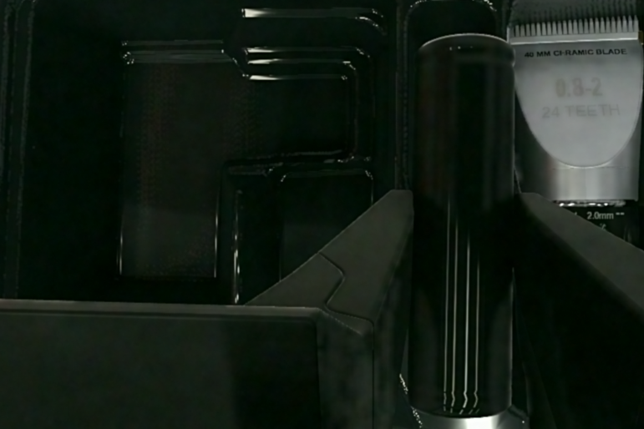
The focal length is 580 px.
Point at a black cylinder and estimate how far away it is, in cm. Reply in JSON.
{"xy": [460, 86], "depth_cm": 10.1}
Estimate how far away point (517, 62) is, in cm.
17.6
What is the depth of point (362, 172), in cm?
19.1
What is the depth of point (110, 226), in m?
0.190
